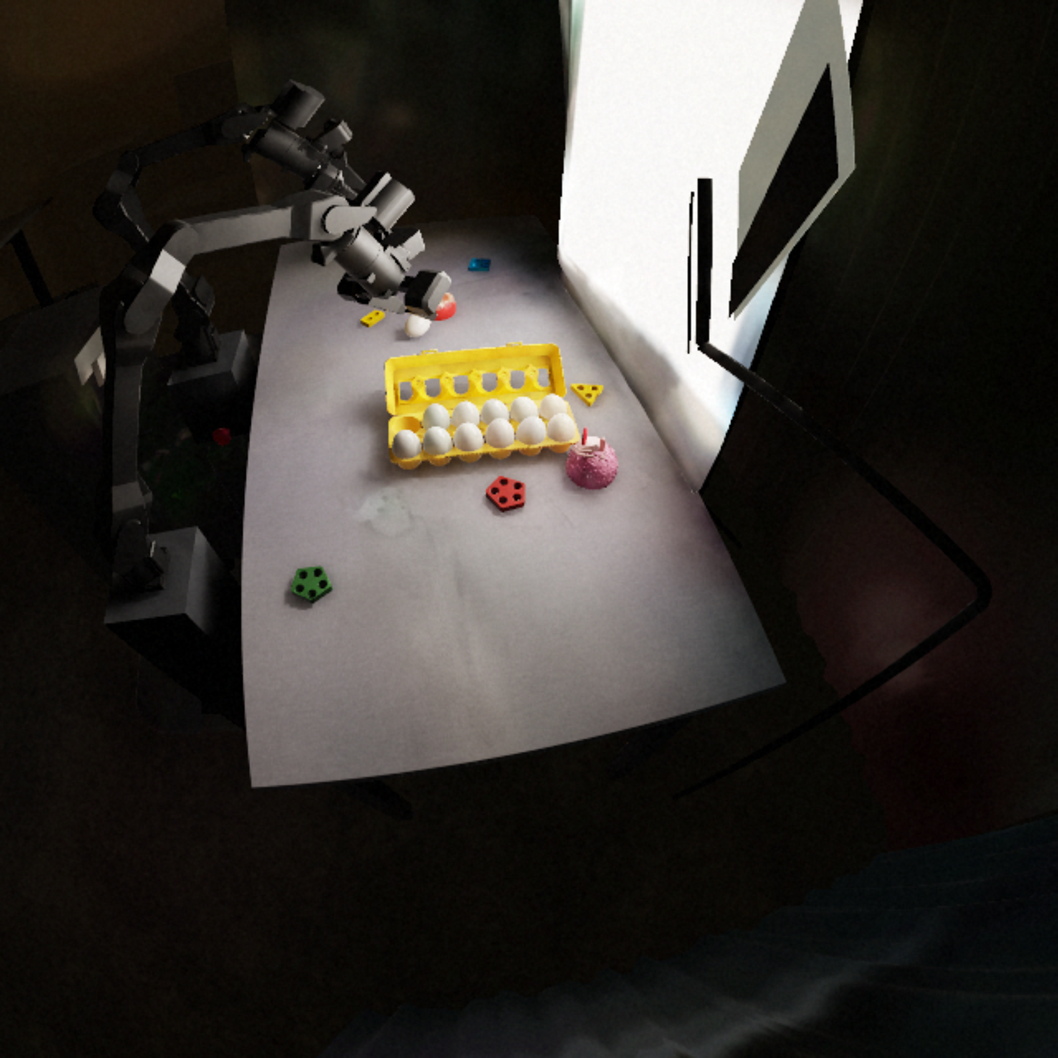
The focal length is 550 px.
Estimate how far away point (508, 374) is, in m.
0.81
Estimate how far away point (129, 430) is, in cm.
49.3
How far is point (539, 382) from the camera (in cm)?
87.6
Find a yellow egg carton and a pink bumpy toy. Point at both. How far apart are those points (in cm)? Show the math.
Yellow egg carton: at (503, 359), depth ≈ 84.3 cm
Pink bumpy toy: at (595, 460), depth ≈ 72.5 cm
Difference in the image plane ≈ 21.9 cm
Depth difference = 84.3 - 72.5 = 11.8 cm
Straight-line distance = sqrt(difference in the image plane^2 + depth difference^2) = sqrt(21.9^2 + 11.8^2) = 24.9 cm
